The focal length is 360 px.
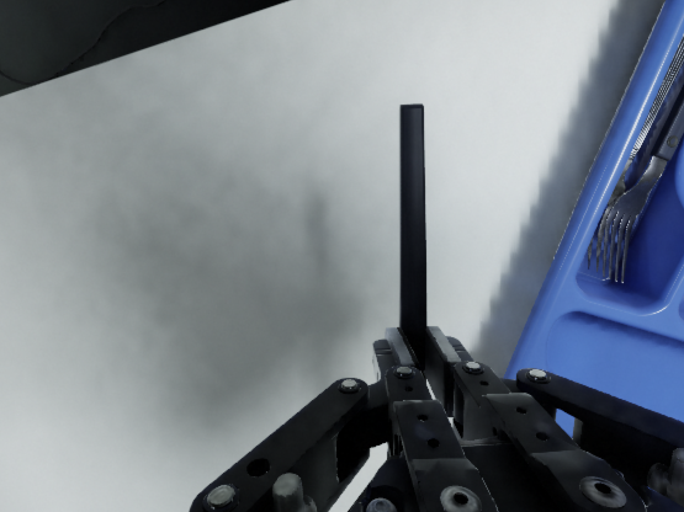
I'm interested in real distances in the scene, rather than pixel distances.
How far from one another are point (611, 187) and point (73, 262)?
0.38 m

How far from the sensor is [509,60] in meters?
0.24

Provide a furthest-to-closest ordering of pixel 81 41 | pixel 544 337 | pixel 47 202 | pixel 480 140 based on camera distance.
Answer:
pixel 81 41
pixel 47 202
pixel 480 140
pixel 544 337

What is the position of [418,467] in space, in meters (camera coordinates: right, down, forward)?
(0.015, 0.041, 0.068)

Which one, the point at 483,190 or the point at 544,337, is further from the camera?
the point at 483,190

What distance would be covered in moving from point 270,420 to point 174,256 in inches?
6.27

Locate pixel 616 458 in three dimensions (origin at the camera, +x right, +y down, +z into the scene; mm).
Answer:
(71, 53, 90)

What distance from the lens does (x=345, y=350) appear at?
28.9cm

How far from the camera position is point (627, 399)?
10.78 inches

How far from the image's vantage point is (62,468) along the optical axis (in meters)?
0.34

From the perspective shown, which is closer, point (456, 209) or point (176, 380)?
point (456, 209)

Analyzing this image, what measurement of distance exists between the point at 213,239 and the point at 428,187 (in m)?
0.17

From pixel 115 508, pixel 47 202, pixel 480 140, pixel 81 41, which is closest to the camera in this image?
pixel 480 140

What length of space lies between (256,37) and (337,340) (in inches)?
8.88

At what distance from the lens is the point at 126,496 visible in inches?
13.29

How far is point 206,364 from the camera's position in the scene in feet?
0.99

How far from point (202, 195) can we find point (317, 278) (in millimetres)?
106

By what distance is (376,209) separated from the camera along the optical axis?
0.27 m

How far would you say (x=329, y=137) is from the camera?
0.26m

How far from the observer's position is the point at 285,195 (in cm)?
26.8

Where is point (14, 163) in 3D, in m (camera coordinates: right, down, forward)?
(-0.247, -0.070, 0.281)

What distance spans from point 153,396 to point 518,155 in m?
0.35

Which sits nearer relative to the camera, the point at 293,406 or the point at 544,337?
the point at 544,337
